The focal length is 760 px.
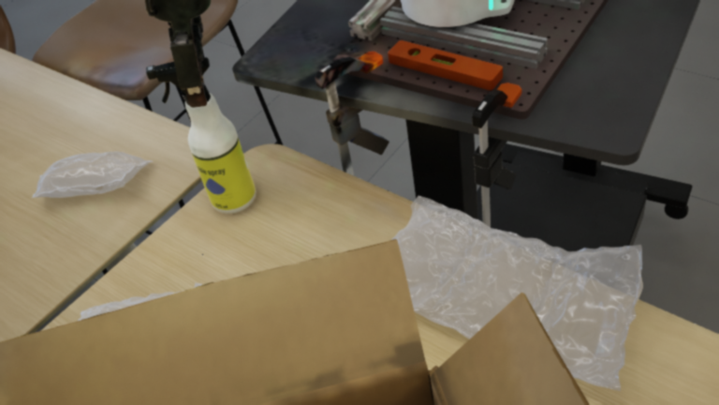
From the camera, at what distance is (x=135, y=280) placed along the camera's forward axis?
3.425ft

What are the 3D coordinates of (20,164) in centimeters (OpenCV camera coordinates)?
(-56.7, -6.3, 126.3)

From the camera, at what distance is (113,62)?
192.3 centimetres

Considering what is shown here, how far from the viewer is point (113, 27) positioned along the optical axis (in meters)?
2.056

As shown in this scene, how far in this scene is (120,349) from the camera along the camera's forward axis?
569mm

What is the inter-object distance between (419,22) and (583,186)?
119.1 centimetres

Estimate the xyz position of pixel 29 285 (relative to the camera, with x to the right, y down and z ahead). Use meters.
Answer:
(-0.466, 0.117, 1.067)

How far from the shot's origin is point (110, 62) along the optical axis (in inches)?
75.81

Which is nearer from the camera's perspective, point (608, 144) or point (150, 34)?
point (608, 144)

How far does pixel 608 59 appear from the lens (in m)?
1.036

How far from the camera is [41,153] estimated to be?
1277 millimetres

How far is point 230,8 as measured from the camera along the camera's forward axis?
199.8cm

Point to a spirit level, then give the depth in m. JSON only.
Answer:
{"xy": [429, 63], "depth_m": 1.036}

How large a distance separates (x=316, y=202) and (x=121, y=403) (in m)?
0.567

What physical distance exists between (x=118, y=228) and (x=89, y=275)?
0.090 m

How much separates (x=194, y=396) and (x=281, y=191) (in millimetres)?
581

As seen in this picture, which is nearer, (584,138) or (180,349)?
(180,349)

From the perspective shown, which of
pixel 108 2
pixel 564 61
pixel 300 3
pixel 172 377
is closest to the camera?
pixel 172 377
